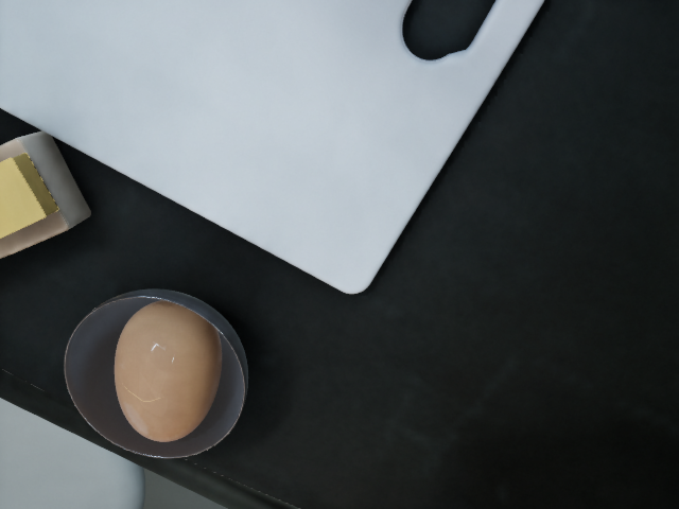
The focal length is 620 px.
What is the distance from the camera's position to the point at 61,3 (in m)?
0.233

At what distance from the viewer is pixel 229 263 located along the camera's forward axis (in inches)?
10.64

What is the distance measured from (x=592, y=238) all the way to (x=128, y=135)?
0.191m

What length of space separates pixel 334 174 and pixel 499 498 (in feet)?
0.582

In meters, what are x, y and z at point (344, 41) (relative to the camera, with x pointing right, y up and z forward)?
(0.002, 0.078, 0.229)

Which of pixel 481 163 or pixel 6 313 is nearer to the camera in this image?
pixel 481 163

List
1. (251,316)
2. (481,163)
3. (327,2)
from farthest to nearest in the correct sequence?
(251,316), (481,163), (327,2)

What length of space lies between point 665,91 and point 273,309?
0.587ft

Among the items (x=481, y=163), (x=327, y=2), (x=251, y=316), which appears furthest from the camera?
(x=251, y=316)

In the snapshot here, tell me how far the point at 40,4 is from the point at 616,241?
0.242m

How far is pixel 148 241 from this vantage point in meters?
0.270

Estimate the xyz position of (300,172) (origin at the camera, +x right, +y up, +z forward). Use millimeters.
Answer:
(-15, 33, 247)

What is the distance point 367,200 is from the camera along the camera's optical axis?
24.8cm

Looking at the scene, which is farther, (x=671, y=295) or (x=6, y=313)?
(x=6, y=313)

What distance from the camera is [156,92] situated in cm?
24.1

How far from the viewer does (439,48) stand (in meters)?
0.234

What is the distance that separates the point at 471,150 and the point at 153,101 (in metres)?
0.126

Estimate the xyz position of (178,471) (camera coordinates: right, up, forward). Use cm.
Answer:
(-8.0, -10.8, 31.1)

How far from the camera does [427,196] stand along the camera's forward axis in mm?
254

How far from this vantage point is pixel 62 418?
30.6 centimetres

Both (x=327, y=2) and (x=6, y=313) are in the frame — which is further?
(x=6, y=313)

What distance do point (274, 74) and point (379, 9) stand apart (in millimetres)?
45

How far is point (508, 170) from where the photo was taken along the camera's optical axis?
24.8cm
